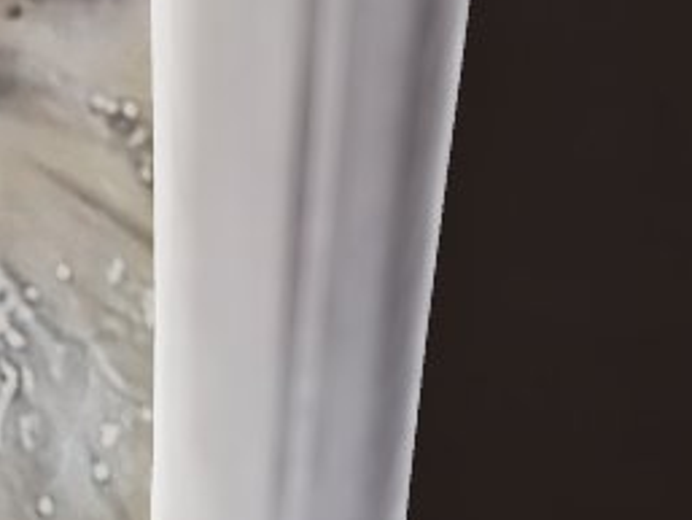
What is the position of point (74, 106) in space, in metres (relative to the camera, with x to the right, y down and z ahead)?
(-0.060, -0.033, 0.280)

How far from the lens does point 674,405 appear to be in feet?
0.356

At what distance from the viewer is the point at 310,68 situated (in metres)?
0.042

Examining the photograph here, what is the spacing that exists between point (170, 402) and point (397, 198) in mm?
13

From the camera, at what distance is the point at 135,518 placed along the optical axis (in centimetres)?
27.2

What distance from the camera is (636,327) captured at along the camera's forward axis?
107 millimetres

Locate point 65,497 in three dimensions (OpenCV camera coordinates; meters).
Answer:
(-0.064, 0.054, 0.283)

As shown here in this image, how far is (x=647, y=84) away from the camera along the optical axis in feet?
0.330

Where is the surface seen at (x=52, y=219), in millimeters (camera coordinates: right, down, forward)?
(-66, -9, 288)

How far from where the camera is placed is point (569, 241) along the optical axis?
105mm

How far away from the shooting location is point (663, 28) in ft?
0.326

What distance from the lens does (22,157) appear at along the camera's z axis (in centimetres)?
28.9

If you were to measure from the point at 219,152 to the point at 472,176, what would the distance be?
6.1 centimetres

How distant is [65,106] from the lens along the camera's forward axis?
0.281 metres
